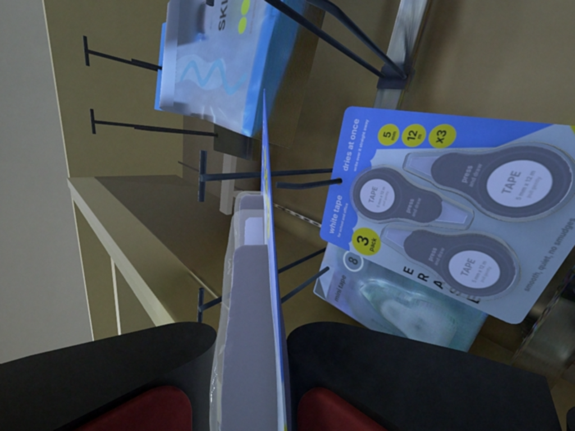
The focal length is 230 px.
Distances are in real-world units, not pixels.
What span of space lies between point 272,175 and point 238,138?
25.7 cm

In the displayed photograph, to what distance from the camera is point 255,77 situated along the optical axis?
191 mm

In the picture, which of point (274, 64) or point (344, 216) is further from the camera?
point (344, 216)

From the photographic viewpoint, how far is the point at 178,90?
270 millimetres

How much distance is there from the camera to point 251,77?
0.635 ft

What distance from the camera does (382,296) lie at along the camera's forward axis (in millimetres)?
234

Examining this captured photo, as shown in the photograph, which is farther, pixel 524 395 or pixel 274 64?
pixel 274 64

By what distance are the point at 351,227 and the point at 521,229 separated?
115 mm

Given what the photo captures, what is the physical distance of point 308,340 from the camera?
0.065 meters

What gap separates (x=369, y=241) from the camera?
0.214m

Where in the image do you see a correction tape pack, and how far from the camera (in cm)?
(250, 354), 5.8 cm

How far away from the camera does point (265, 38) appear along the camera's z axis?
0.599 ft

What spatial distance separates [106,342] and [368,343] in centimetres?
7.2

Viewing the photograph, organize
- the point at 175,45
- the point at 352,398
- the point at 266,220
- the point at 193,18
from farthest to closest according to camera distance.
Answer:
1. the point at 175,45
2. the point at 193,18
3. the point at 266,220
4. the point at 352,398

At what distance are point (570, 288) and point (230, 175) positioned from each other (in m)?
0.309

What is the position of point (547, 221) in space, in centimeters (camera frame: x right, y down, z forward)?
(15.7, 0.4, 14.1)

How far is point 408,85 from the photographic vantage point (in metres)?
0.273

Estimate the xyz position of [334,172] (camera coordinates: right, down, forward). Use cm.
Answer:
(4.4, -4.1, 22.0)

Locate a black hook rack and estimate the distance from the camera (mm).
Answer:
(401, 78), 269 mm
